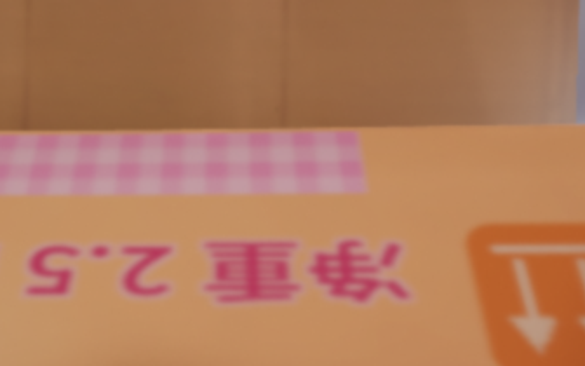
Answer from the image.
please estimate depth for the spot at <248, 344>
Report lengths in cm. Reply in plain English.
The spot at <248, 344> appears at a camera distance of 19.6 centimeters.
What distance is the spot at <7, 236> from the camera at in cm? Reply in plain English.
The spot at <7, 236> appears at a camera distance of 21.4 centimeters.
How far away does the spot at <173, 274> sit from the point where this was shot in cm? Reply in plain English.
The spot at <173, 274> sits 20.8 centimeters from the camera.
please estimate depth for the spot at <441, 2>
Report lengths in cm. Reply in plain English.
The camera is separated from the spot at <441, 2> by 32.1 centimeters.
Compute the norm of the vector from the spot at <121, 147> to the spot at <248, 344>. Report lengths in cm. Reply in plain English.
The vector from the spot at <121, 147> to the spot at <248, 344> has a length of 6.8 centimeters.
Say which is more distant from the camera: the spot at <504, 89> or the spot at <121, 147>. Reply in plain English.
In terms of distance to the camera, between the spot at <504, 89> and the spot at <121, 147> the larger belongs to the spot at <504, 89>.
